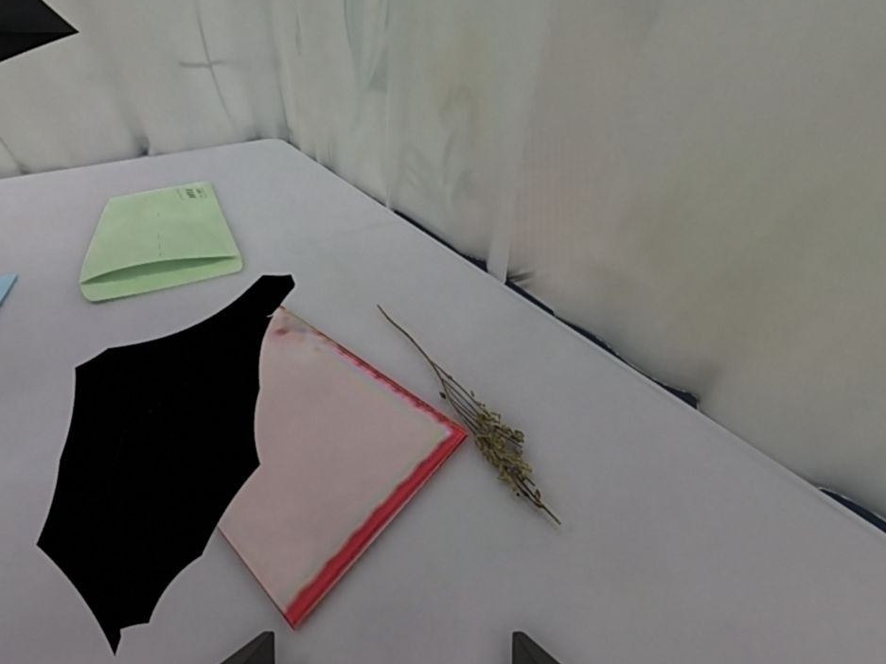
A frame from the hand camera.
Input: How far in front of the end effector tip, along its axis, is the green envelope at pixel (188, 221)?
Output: 0.246 m along the approach axis.
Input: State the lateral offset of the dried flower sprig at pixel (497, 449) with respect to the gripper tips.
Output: Should be 0.045 m right.
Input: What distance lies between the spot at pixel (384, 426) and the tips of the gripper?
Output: I'd put it at 0.092 m.
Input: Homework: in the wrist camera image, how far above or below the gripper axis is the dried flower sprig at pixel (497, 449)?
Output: Shift 0.037 m up to line up.
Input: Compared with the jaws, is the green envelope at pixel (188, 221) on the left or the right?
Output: Left, no doubt.
